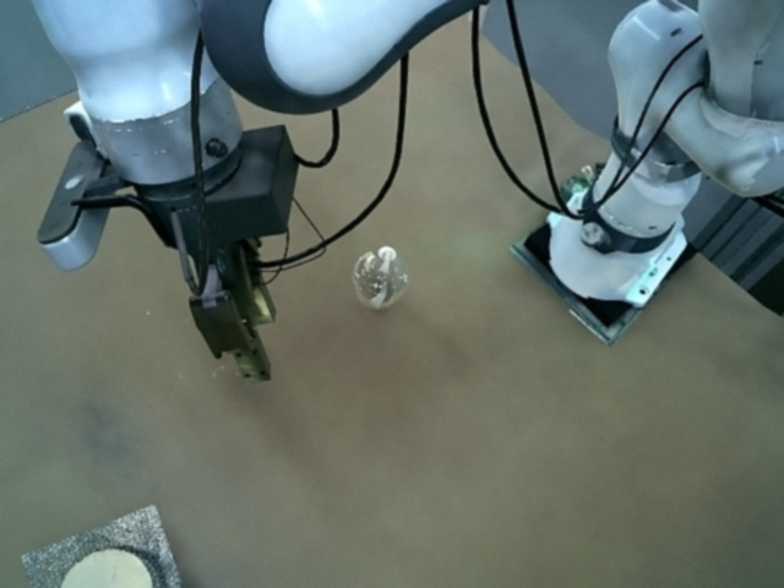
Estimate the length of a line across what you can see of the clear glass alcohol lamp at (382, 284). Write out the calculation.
Actual span ≈ 7.7 cm
Endpoints: (372, 251), (390, 306)
Span in pixels = sqrt((390 - 372)^2 + (306 - 251)^2) = 58 px
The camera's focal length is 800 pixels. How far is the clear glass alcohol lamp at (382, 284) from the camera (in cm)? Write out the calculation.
Distance from the camera = focal length * actual span / span in pixels = 800 * 7.7 / 58 = 106.2 cm
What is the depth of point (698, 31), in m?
0.842
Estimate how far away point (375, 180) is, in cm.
119.3
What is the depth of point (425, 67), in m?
1.328
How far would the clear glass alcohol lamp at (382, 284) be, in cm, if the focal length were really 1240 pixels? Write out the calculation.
Distance from the camera = focal length * actual span / span in pixels = 1240 * 7.7 / 58 = 164.6 cm
